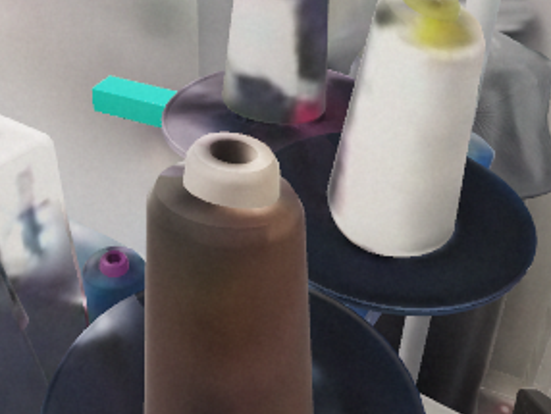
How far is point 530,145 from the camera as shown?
607 mm

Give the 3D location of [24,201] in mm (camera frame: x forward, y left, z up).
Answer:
(451, 163, 4)

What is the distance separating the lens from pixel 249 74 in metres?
0.441

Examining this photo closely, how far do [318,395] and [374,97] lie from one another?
127 millimetres

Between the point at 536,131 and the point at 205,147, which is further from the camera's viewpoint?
the point at 536,131

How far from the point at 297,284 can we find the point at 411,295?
0.439 ft

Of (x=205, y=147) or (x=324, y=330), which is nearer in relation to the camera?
(x=205, y=147)

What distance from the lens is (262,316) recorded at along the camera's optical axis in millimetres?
193

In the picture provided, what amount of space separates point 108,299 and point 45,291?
0.133 meters

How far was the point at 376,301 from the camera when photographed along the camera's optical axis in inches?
12.54

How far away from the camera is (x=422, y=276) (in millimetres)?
332

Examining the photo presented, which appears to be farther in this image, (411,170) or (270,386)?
(411,170)

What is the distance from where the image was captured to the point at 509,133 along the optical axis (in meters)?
0.606

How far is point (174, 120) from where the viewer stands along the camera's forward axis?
1.528 feet

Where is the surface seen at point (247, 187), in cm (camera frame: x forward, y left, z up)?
(18.3, 0.7, 0.5)

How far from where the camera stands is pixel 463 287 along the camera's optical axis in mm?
328
